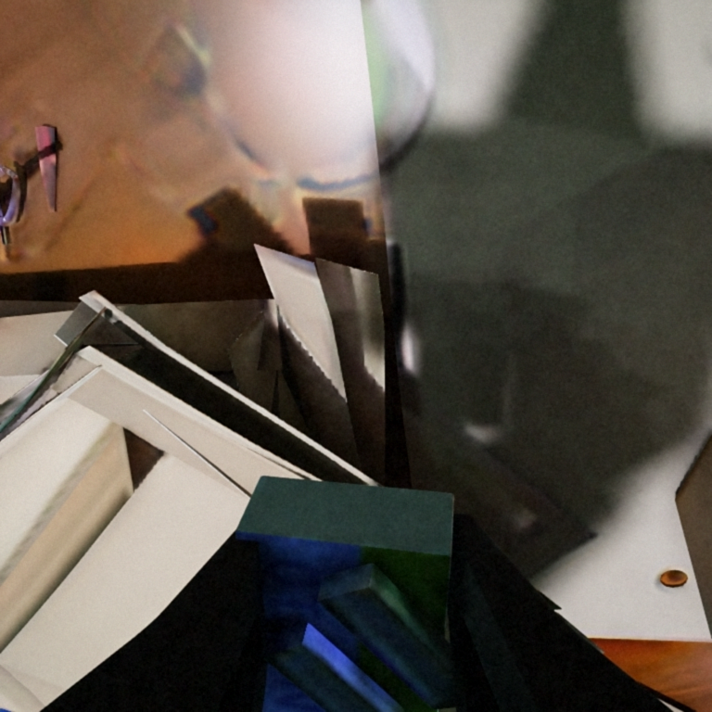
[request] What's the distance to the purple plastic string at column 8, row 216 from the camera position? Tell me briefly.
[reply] About 0.253 m.
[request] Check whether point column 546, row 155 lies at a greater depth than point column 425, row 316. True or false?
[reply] False
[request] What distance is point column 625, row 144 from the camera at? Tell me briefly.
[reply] Roughly 0.210 m.
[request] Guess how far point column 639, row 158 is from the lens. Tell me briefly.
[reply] Depth: 0.211 m.
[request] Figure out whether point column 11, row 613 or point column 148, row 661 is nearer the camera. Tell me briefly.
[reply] Going with point column 148, row 661.
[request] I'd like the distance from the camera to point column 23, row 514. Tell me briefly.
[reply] 0.225 m, roughly.
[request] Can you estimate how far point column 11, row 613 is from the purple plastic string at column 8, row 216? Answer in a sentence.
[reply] That's roughly 0.140 m.
